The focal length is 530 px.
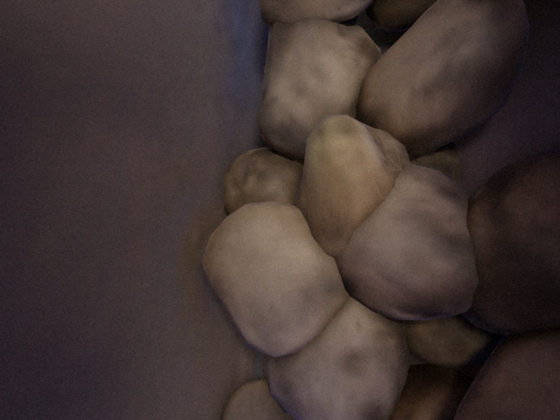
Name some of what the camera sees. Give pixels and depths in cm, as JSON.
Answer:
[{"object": "loose potato", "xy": [345, 168], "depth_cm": 15.5}]

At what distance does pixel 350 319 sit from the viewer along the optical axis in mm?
173

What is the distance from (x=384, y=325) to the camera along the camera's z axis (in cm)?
17.1

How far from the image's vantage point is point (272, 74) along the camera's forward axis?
0.196 meters

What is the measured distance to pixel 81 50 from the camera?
16.3cm

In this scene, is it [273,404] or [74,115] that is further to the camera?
[273,404]

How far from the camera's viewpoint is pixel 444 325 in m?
0.172

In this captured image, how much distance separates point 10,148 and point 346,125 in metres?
0.093

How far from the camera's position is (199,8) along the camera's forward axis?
208 mm

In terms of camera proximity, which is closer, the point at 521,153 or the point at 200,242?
the point at 521,153

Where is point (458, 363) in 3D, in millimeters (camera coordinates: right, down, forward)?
(61, 52, 177)

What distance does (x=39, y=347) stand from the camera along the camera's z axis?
0.492 feet

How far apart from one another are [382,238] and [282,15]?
90 millimetres

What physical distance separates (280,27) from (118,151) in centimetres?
7.2

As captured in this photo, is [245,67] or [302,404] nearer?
[302,404]

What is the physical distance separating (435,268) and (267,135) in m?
0.087

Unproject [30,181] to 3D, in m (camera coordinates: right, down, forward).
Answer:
(-0.068, -0.008, 0.148)

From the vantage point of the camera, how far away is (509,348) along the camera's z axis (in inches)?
5.75
